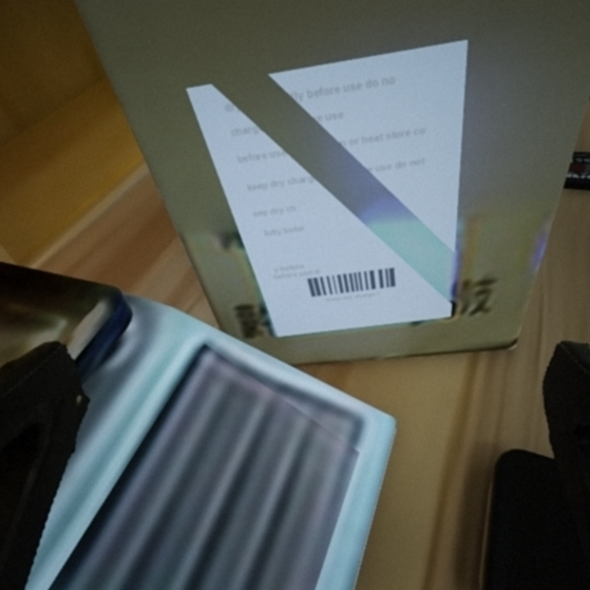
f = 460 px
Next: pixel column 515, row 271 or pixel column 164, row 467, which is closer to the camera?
Pixel column 164, row 467
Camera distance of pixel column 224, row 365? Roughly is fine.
21 centimeters
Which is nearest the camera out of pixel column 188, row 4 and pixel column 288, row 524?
Pixel column 188, row 4
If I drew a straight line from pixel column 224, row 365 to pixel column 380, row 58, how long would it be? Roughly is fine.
14 centimeters
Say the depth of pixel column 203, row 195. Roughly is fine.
21 centimeters
